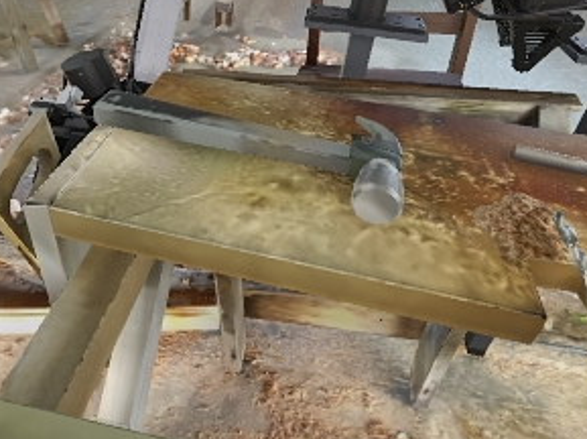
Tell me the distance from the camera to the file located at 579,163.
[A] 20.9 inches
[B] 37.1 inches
A
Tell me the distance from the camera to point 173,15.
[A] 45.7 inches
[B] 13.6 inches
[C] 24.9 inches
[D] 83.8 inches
C
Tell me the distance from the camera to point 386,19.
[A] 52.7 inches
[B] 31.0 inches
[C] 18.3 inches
B
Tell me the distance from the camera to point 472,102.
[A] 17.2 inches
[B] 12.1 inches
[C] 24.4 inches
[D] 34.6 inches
C
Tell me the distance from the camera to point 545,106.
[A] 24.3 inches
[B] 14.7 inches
A
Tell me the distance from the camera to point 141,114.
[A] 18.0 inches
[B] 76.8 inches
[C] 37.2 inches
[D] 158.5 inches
A
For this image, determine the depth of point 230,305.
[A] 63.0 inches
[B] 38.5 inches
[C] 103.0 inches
B
